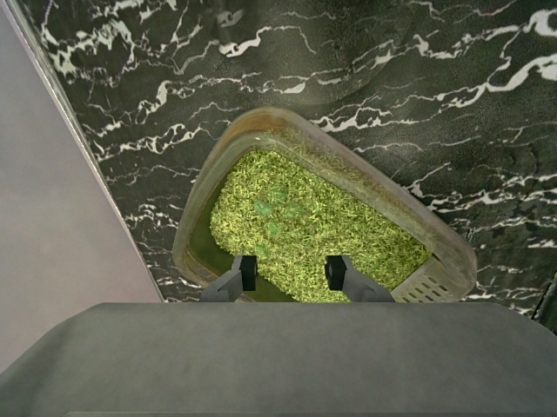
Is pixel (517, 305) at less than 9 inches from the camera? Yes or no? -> No
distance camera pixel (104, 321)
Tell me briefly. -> 3.2 inches from the camera.
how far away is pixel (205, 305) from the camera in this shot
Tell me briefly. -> The depth is 3.5 inches.
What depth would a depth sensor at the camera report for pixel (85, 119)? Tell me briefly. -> Around 12.5 inches.
